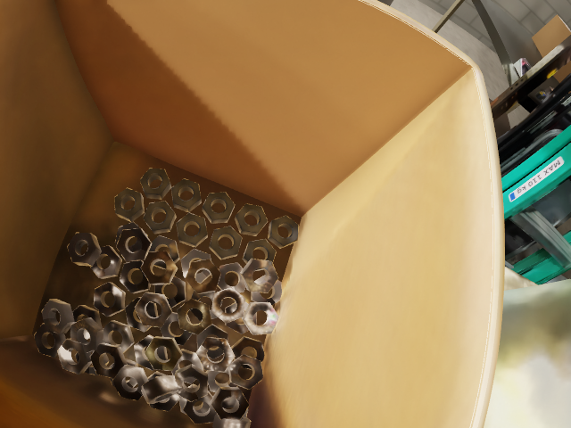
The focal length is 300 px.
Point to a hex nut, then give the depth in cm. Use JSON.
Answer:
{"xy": [202, 290], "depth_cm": 10.9}

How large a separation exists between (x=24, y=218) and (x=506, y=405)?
18.1 cm

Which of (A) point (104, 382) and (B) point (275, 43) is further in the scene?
(A) point (104, 382)

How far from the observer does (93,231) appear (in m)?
0.12

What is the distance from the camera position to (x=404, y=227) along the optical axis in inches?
2.17

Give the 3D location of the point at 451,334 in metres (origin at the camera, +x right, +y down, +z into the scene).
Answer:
(0.023, 0.017, 0.034)

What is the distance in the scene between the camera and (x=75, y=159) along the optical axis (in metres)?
0.10

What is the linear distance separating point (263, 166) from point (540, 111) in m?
1.00

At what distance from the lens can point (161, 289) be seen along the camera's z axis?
0.11 metres

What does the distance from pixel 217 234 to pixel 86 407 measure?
3.38 inches

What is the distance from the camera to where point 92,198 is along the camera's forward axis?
0.12 metres

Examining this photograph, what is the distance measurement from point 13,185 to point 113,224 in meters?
0.06

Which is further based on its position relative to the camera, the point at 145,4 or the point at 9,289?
the point at 9,289

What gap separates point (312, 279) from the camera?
9.3cm

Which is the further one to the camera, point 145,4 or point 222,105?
point 222,105

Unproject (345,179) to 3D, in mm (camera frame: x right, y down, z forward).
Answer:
(20, -12, 99)

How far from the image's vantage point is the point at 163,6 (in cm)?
5.1

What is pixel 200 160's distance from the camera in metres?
0.12
